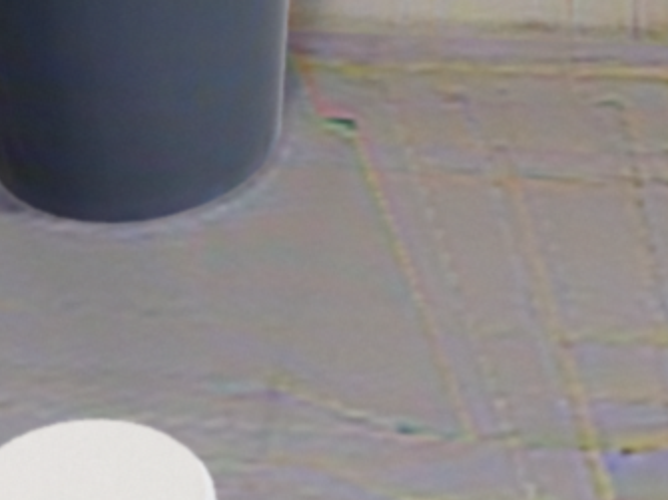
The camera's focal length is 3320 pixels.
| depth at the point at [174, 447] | 393 mm. |
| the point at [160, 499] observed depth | 385 mm. |
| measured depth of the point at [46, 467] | 391 mm. |
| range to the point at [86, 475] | 390 mm. |
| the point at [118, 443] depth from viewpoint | 394 mm. |
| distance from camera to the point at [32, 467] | 391 mm. |
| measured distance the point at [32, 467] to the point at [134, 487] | 13 mm. |
